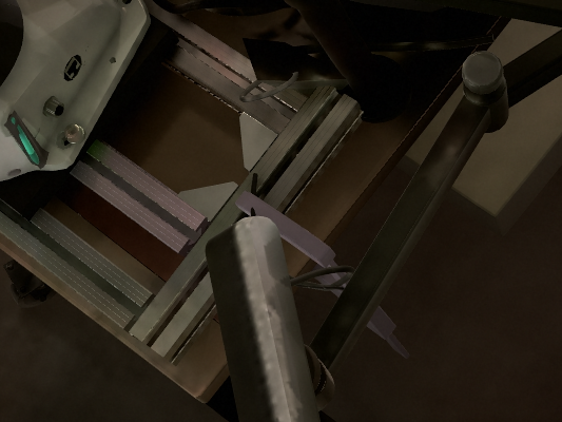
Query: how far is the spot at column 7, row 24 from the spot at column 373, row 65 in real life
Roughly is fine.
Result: approximately 0.3 m
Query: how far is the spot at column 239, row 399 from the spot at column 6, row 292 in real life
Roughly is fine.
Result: approximately 1.4 m
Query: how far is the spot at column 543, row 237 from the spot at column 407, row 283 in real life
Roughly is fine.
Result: approximately 0.2 m
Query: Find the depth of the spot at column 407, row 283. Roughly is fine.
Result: approximately 2.3 m
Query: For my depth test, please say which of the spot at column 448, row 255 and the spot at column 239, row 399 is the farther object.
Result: the spot at column 448, row 255
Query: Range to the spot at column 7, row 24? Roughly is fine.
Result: approximately 1.4 m
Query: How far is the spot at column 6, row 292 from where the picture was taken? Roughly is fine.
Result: approximately 2.4 m
